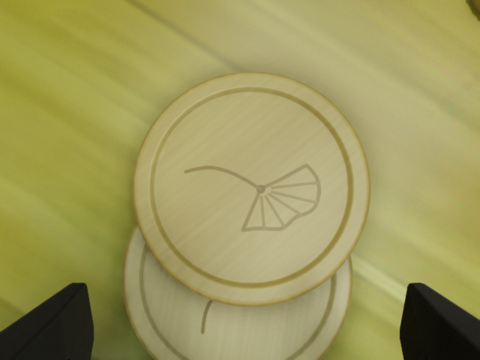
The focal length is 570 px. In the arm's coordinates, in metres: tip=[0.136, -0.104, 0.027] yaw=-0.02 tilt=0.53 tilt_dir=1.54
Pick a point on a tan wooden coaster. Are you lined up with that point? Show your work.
Tan wooden coaster: at (238, 211)
Where the gripper would land: (242, 265)
Gap right in the picture ≈ -0.001 m
Gap up in the picture ≈ 0.017 m
Picture right, in the arm's axes = (cos(yaw), sin(yaw)) = (cos(-0.02), sin(-0.02)) = (1.000, -0.020)
Picture up, in the arm's axes = (-sin(yaw), cos(yaw)) = (0.020, 1.000)
Move = gap right × picture right + gap up × picture up = -0.001 × (1.000, -0.020) + 0.017 × (0.020, 1.000) = (-0.001, 0.017) m
New position = tip + move = (0.136, -0.104) + (-0.001, 0.017) = (0.135, -0.087) m
Distance to move = √((-0.001)² + 0.017²) = 0.017 m
Lined up (within 0.02 m)? 0.017 < 0.02, so yes
